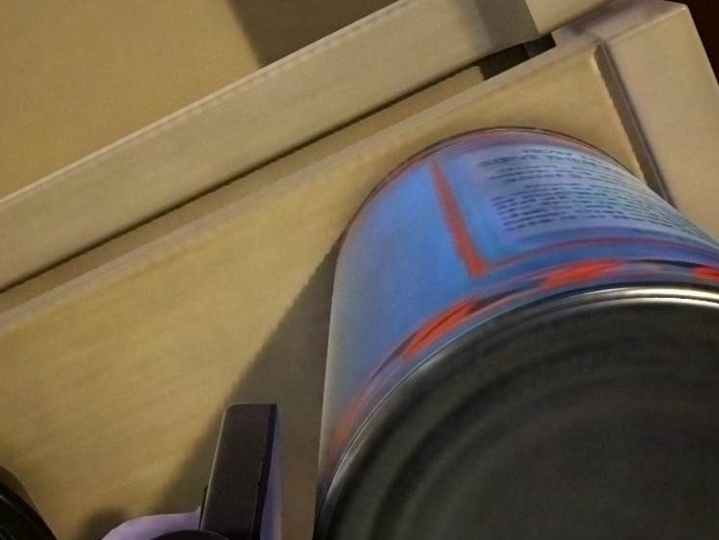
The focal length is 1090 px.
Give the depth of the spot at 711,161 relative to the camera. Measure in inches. 8.9 in
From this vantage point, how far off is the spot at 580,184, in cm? 17.1 cm
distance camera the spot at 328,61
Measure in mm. 263 mm
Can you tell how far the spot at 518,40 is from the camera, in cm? 25.4 cm
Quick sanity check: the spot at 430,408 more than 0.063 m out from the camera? yes
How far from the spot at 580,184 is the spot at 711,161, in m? 0.068 m
